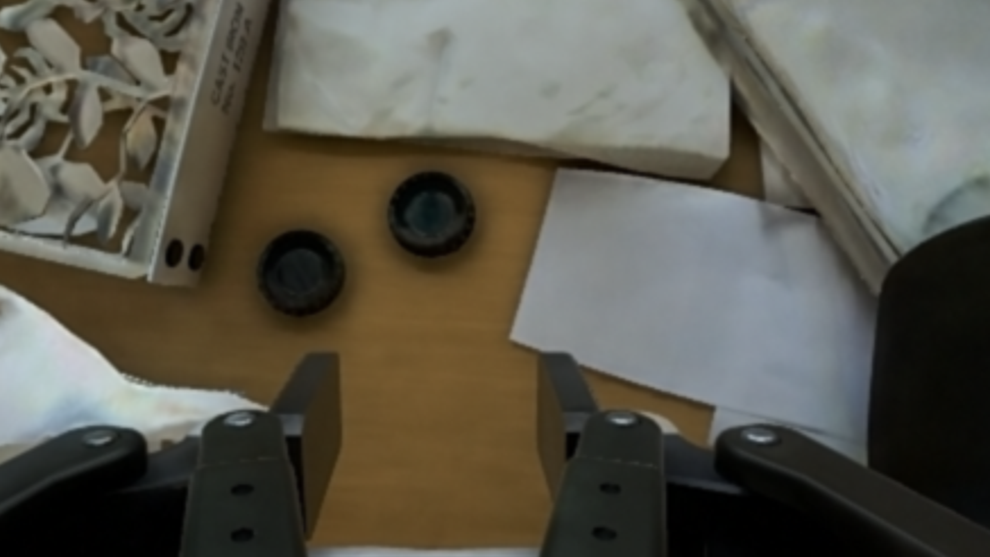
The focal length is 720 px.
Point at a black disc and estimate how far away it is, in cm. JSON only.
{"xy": [433, 211], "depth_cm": 26.2}
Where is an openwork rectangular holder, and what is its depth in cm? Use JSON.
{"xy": [173, 236], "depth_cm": 23.7}
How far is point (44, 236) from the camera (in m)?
0.271
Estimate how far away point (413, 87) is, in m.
0.263
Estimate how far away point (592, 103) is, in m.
0.257
